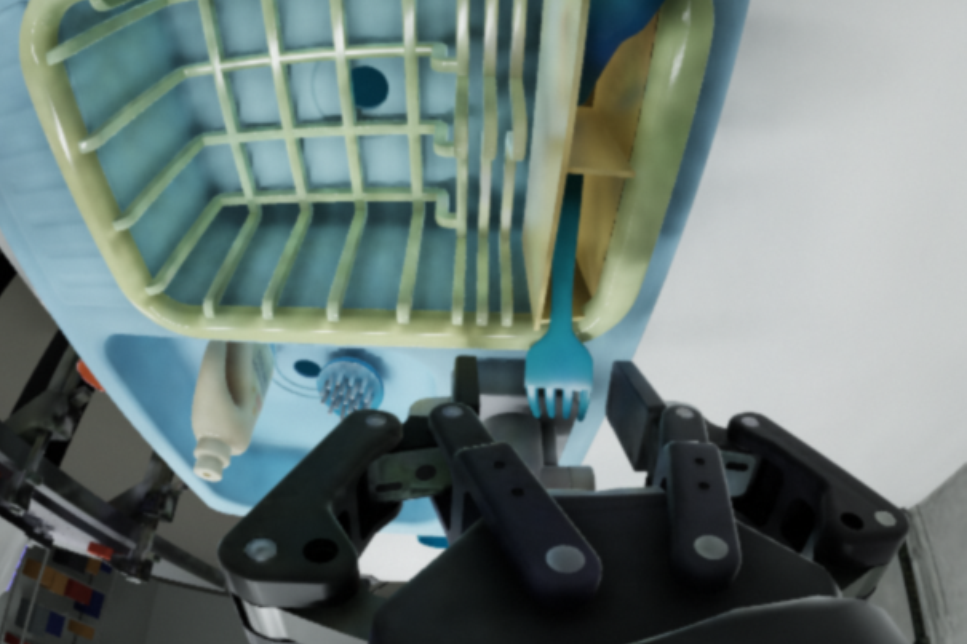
Q: For a straight-on approach to the blue brush at column 346, row 382, what lateral and vertical repositioning does the gripper need first?
A: Left 4 inches and down 2 inches
Q: I need to line up with point column 282, row 248. How far sideways?
A: Left 4 inches
Q: Does pointing the jaws straight at point column 282, row 248 require an upward or a downward shift in the gripper camera image?
A: Up
